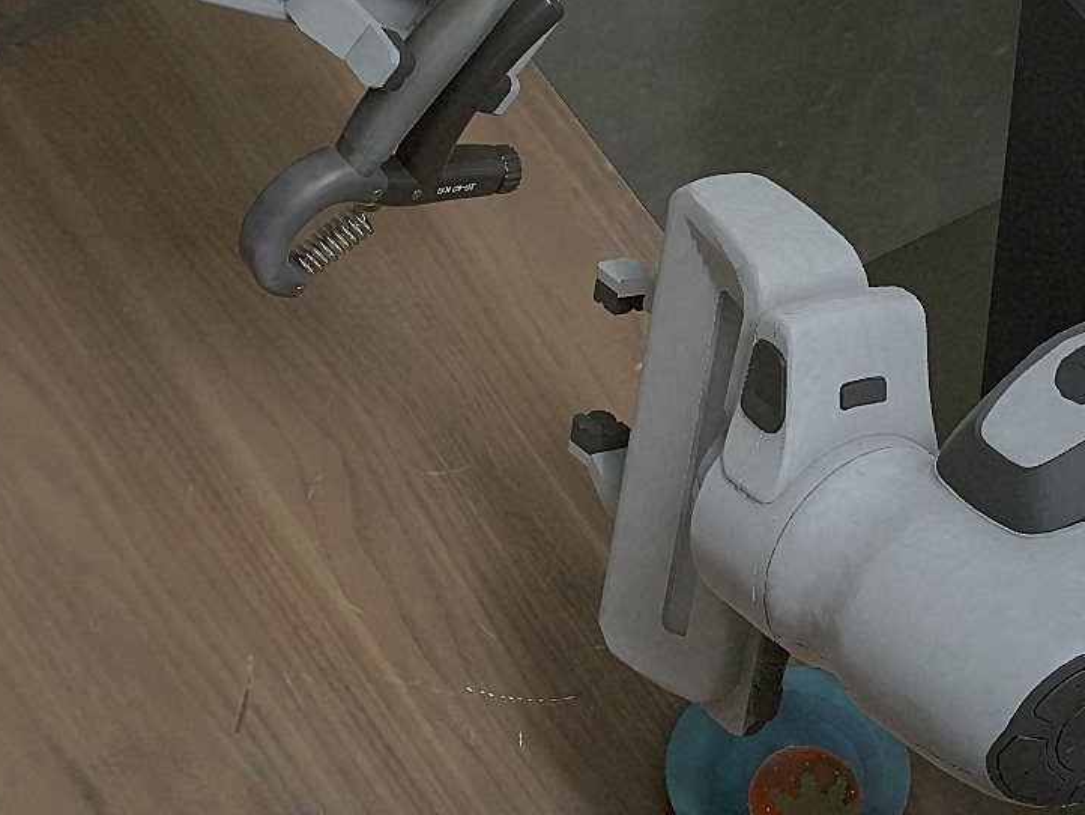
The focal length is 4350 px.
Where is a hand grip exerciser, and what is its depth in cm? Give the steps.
Location: (355, 167)
Endpoints: (289, 297), (560, 3)
Size in pixels = √((560 - 289)² + (297 - 3)²) = 400 px
Physical size ≈ 15.6 cm
Depth = focal length × physical size / size in pixels = 4350 × 15.6 / 400 = 169.7 cm
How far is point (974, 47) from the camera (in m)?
2.877
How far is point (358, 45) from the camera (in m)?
1.621
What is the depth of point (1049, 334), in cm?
220.4
